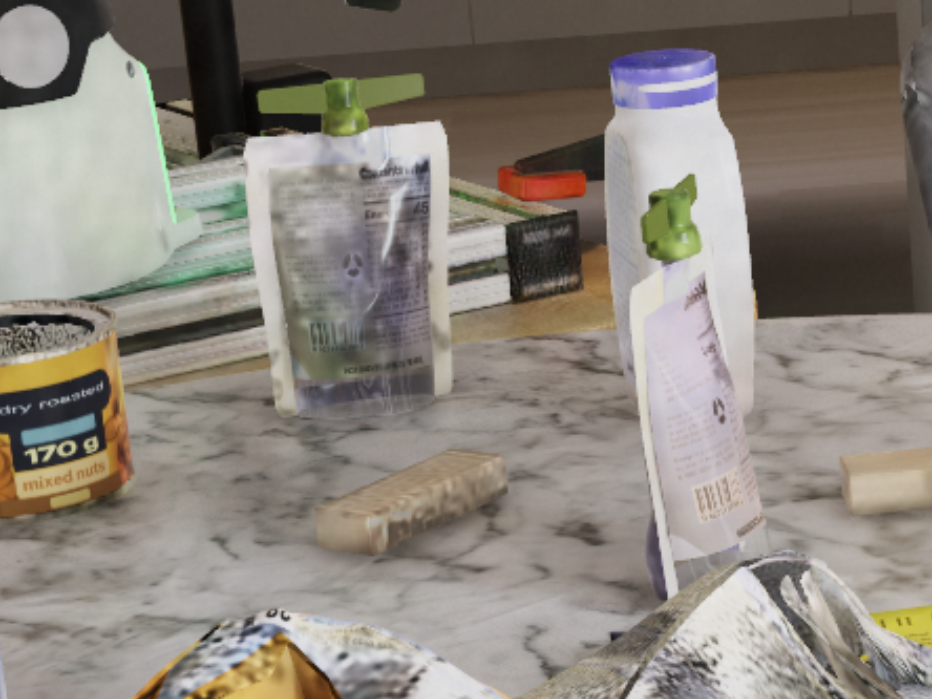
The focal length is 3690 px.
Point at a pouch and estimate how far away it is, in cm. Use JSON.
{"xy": [368, 343], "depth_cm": 143.2}
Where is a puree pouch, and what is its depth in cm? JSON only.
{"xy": [679, 450], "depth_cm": 118.6}
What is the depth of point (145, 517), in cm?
134.1
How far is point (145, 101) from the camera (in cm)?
166.1
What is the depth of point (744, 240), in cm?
137.0
